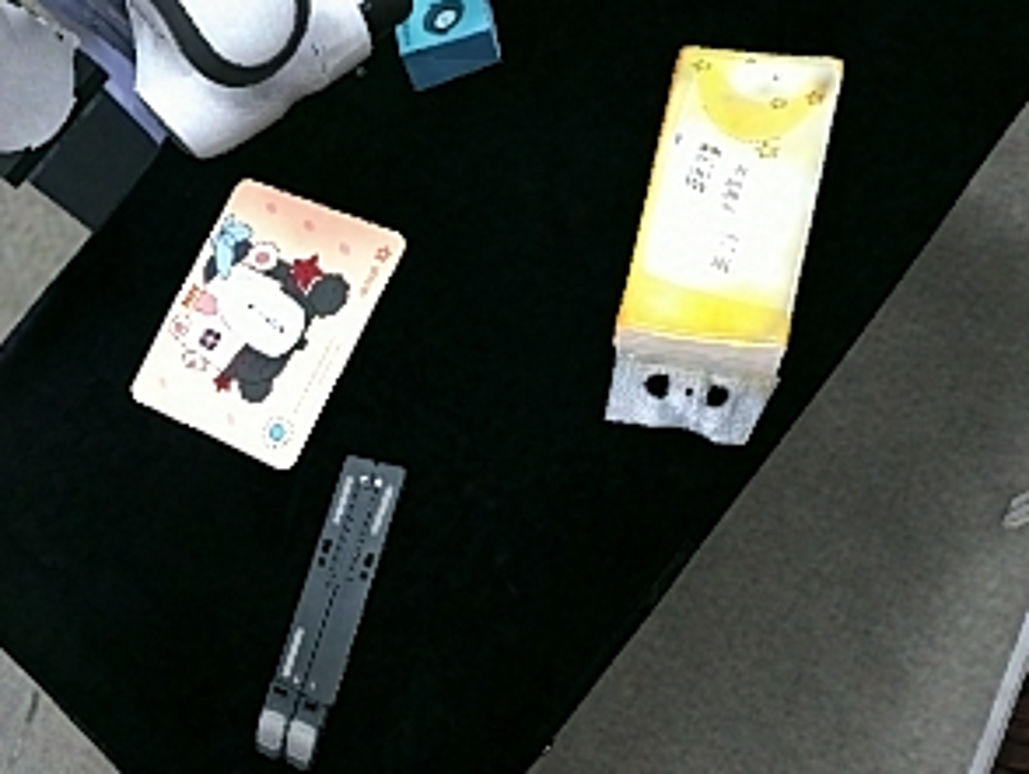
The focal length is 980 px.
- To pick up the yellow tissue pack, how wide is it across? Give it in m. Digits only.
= 0.129
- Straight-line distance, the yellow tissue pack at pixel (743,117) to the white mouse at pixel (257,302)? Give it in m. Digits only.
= 0.465
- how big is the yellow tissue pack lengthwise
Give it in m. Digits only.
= 0.318
